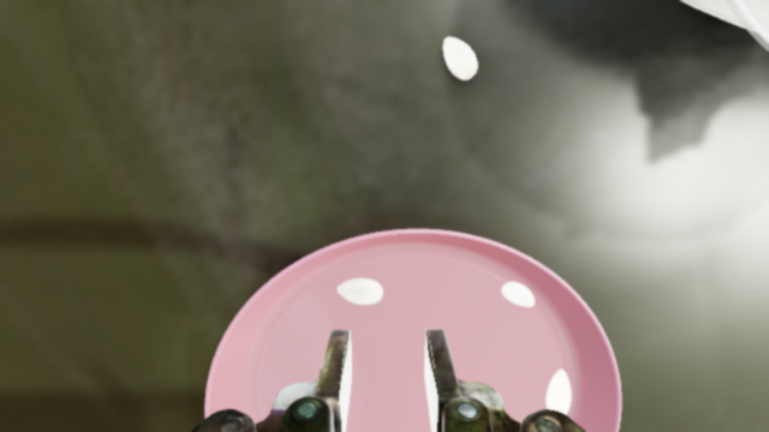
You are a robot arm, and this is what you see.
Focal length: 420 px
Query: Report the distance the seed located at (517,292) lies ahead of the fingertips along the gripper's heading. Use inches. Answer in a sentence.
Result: Projected onto the approach axis, the distance from the fingertips to the seed located at (517,292) comes to 1.5 in.
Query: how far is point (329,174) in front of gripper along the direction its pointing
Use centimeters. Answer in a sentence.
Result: In the gripper's forward direction, the gap from the tips to point (329,174) measures 4.6 cm.
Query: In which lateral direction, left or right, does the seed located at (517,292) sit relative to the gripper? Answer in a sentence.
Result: Relative to the end effector, the seed located at (517,292) falls on the right.
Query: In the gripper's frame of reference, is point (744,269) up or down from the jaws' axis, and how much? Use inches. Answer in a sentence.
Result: The TCP, moving up or down in the end effector's frame to center on point (744,269), needs to go 0.5 in up.
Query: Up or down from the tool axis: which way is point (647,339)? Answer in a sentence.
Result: In the gripper's own frame, pointing straight at point (647,339) requires the gripper to move down.
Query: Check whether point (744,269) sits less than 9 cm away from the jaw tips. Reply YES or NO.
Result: NO
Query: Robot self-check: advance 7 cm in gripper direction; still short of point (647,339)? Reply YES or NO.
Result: NO
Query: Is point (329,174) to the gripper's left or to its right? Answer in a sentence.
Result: From the hand's current position, point (329,174) is to the left.
